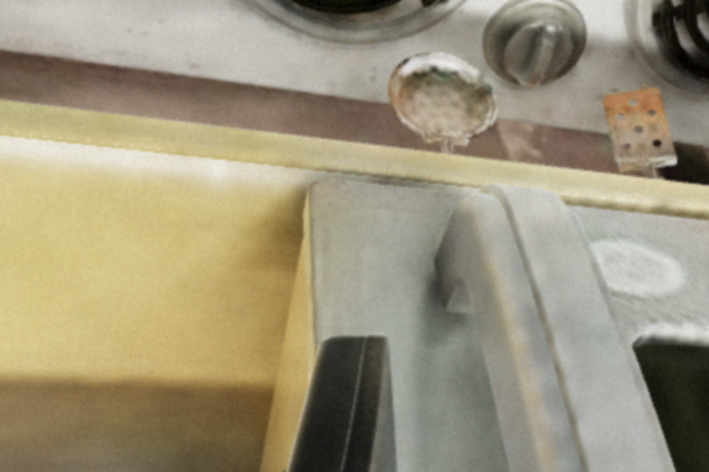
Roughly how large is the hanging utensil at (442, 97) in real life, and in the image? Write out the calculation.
True size ≈ 4.6 cm
Opposite edges: (404, 59), (479, 135)
Apparent size = √((479 − 404)² + (135 − 59)²) = 107 px
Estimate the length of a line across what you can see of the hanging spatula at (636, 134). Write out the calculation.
True size ≈ 2.8 cm
Opposite edges: (611, 140), (668, 128)
Apparent size = √((668 − 611)² + (140 − 128)²) = 58 px
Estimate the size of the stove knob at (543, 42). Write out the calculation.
True size ≈ 3.7 cm
Opposite edges: (504, 68), (567, 28)
Apparent size = √((567 − 504)² + (68 − 28)²) = 75 px
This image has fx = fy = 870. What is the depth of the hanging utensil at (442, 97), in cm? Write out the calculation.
Distance = focal length × true size ÷ apparent size = 870 × 4.6 ÷ 107 = 37.4 cm
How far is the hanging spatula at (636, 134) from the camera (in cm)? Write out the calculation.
Distance = focal length × true size ÷ apparent size = 870 × 2.8 ÷ 58 = 42.0 cm
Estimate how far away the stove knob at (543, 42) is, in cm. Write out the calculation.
Distance = focal length × true size ÷ apparent size = 870 × 3.7 ÷ 75 = 42.9 cm
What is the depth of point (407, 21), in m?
0.416
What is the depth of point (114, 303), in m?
0.199
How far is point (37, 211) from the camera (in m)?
0.174
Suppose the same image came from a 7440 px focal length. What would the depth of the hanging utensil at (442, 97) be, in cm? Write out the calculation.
Distance = focal length × true size ÷ apparent size = 7440 × 4.6 ÷ 107 = 319.9 cm
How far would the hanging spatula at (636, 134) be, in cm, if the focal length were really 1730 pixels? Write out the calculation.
Distance = focal length × true size ÷ apparent size = 1730 × 2.8 ÷ 58 = 83.5 cm
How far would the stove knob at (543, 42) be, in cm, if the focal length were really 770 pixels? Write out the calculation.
Distance = focal length × true size ÷ apparent size = 770 × 3.7 ÷ 75 = 38.0 cm
